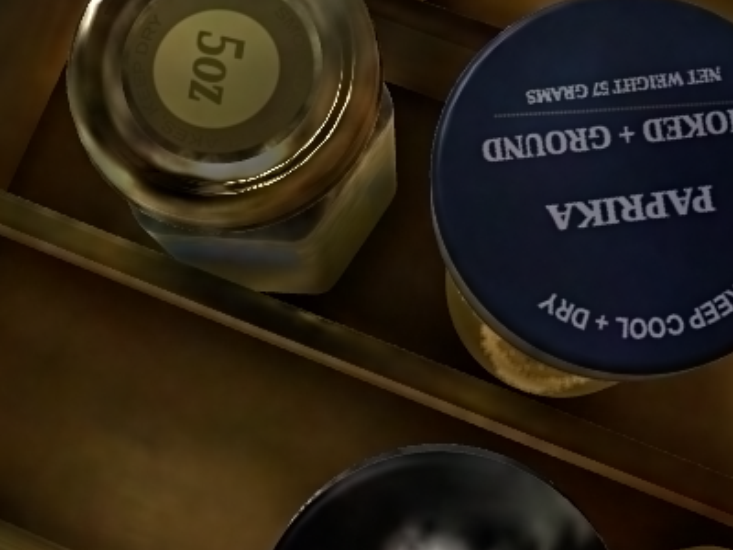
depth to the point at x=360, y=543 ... 0.15 m.
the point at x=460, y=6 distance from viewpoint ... 0.26 m.
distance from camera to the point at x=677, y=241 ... 0.14 m.
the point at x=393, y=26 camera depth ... 0.22 m.
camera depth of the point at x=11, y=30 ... 0.23 m.
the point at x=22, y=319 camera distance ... 0.25 m.
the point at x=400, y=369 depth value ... 0.21 m.
